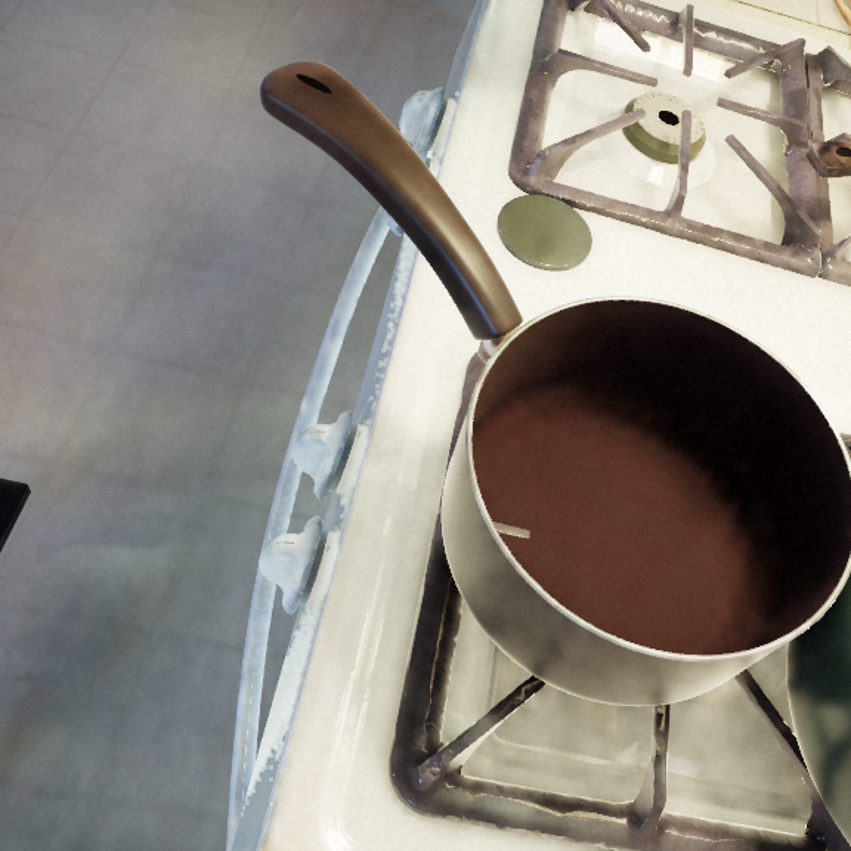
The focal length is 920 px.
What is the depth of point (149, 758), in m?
1.225
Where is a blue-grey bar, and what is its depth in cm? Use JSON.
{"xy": [346, 313], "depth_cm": 74.2}
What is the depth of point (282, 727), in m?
0.443
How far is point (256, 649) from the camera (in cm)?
58.0
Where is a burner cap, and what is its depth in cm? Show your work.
Pixel: (542, 219)
Opposite edges: (497, 214), (590, 251)
Size in the image = sqrt((590 - 497)^2 + (251 - 214)^2) = 100 px
Real size ≈ 6.7 cm
Depth = focal length * real size / size in the image = 920 * 6.7 / 100 = 61.6 cm
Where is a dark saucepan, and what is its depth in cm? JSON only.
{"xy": [705, 477], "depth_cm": 51.3}
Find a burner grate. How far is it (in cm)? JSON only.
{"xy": [545, 70], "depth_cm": 70.2}
